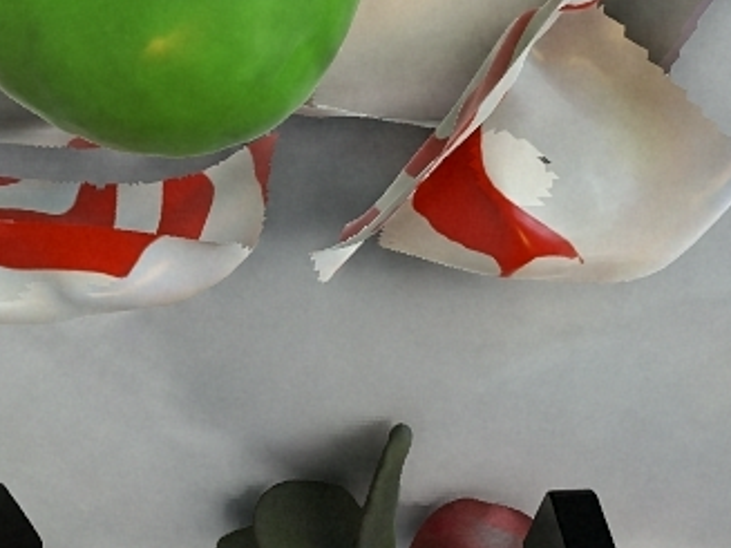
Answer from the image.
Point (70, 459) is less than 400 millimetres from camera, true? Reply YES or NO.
YES

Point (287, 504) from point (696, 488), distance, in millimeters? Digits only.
185

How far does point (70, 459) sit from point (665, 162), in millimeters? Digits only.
278

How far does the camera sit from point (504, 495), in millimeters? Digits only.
284

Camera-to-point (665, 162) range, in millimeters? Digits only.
154

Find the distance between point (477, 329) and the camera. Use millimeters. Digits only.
226

